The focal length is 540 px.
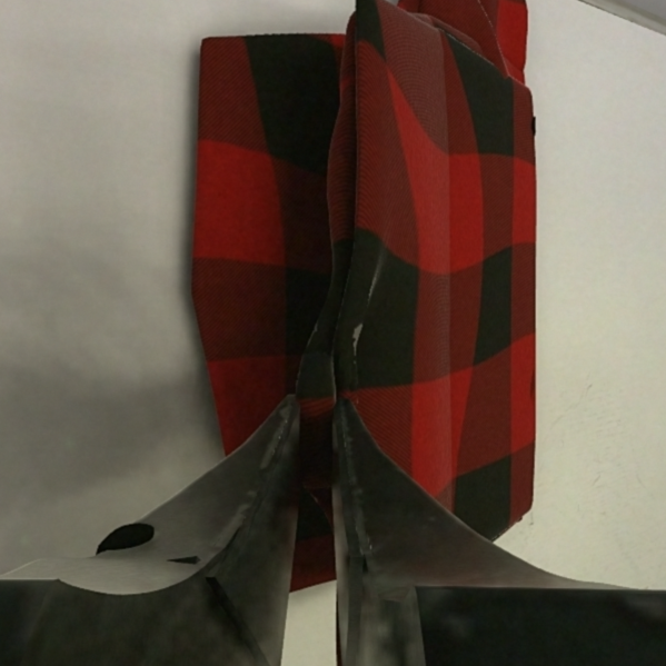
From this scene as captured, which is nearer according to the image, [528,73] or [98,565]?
[98,565]

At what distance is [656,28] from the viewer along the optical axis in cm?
34.7

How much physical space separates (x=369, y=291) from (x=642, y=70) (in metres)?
0.279

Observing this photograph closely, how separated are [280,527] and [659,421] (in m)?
0.324

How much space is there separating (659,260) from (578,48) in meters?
0.137

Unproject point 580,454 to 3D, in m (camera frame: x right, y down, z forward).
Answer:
(0.138, 0.067, 0.301)

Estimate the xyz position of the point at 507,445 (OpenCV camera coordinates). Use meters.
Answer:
(0.074, 0.048, 0.230)

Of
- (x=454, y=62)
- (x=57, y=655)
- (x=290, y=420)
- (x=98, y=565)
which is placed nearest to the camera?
(x=57, y=655)

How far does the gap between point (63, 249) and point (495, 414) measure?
0.168m

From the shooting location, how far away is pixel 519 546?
27.9 cm

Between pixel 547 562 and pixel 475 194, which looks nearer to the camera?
pixel 475 194

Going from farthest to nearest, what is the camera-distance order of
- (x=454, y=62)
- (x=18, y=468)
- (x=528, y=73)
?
(x=528, y=73) → (x=454, y=62) → (x=18, y=468)

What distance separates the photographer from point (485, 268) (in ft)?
0.690

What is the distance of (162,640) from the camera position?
0.043 m

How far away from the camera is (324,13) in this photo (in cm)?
20.5

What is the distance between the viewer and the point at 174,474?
187 mm

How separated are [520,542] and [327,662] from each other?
11.7 cm

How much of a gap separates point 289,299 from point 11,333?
3.33 inches

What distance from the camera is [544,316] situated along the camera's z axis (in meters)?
0.279

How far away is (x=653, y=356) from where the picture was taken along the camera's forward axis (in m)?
0.332

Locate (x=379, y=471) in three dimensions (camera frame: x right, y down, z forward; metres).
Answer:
(0.008, 0.023, 0.091)

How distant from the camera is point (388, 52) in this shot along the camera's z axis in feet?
0.452

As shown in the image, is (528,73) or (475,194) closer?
(475,194)
